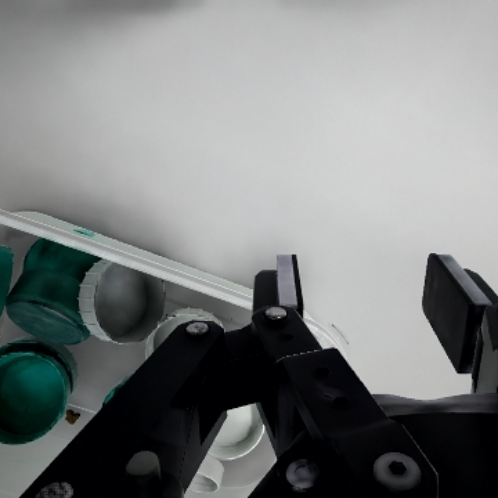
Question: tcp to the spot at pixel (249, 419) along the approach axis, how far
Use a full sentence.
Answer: In the gripper's forward direction, the gap from the tips to the spot at pixel (249, 419) measures 2 inches.

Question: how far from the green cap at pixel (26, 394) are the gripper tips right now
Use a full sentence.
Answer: The green cap at pixel (26, 394) sits 7 inches from the gripper's fingertips.

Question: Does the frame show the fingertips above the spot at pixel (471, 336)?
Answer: Yes.

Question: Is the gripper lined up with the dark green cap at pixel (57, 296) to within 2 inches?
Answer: no

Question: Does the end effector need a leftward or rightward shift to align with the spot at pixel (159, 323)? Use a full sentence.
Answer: Compared with the jaws, the spot at pixel (159, 323) is off to the left.

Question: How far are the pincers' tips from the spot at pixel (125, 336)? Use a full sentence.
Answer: The separation between the fingertips and the spot at pixel (125, 336) measures 5 inches.

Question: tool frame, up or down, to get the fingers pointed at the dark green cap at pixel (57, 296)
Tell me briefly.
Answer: Shift down.

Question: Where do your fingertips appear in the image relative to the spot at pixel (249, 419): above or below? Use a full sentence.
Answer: The fingertips appear above the spot at pixel (249, 419) in the image.

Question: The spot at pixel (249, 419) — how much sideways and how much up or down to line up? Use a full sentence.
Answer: For the TCP to aim directly at the spot at pixel (249, 419), the required in-plane correction is 2 inches to the left and 4 inches down.

